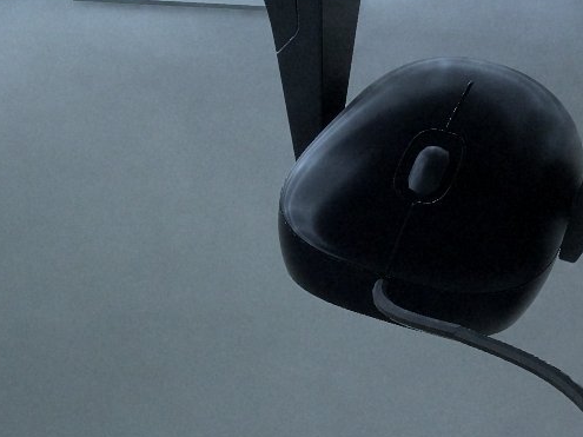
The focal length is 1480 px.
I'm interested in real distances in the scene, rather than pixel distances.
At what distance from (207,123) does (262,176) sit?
0.206 feet

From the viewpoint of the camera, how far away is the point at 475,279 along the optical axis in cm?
29.2

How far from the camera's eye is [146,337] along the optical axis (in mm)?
477

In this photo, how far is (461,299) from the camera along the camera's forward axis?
0.29 metres

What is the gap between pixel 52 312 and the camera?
0.49 meters

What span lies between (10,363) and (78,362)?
0.070ft

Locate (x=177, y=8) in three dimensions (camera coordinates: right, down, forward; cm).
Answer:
(-6.3, -11.5, 81.0)

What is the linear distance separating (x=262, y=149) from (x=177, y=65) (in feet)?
0.37

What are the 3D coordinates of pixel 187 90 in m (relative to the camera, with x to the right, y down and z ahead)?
(-0.049, -0.060, 0.692)

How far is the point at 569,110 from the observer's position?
0.69 metres

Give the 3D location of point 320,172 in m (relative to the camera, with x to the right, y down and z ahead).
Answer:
(0.006, -0.010, 0.310)

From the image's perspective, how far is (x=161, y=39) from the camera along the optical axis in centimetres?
76.0

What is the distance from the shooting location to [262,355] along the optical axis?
470 millimetres

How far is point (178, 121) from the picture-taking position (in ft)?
2.14

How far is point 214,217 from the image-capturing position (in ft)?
1.85

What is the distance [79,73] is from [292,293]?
0.24 m
